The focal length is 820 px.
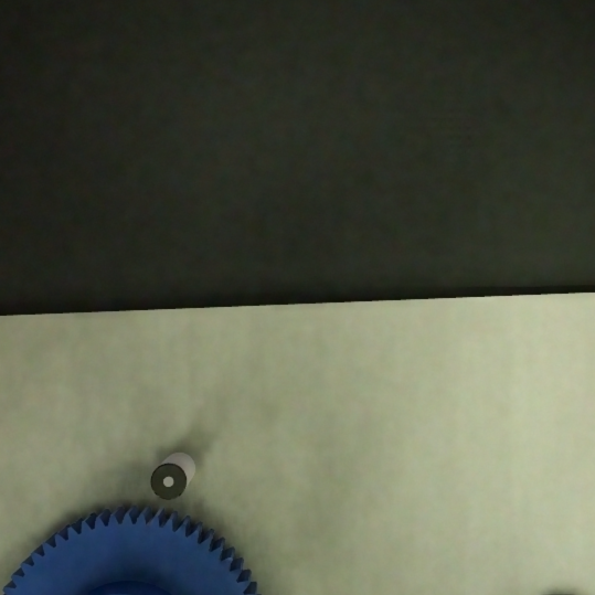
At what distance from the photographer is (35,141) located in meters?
0.205

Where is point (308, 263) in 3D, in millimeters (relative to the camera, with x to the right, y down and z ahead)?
(3, -9, 205)

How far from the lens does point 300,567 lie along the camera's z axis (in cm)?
19.4

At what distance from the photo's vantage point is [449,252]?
20.6cm

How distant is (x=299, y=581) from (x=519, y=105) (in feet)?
0.425

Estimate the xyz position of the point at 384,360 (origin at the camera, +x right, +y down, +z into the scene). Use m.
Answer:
(0.021, 0.015, 0.197)

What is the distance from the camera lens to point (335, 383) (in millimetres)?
196

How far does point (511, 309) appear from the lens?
19.8cm

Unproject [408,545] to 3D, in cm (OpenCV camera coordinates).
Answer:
(2.6, 5.9, 19.4)

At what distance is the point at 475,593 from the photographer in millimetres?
194

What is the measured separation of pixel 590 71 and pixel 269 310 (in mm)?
103

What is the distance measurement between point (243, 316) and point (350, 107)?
0.196 ft

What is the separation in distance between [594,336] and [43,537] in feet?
0.458

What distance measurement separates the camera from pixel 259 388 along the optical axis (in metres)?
0.196

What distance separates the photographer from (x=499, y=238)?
206 millimetres

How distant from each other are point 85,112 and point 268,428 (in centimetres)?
9.1

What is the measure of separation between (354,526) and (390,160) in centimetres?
9.0

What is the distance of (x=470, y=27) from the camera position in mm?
209
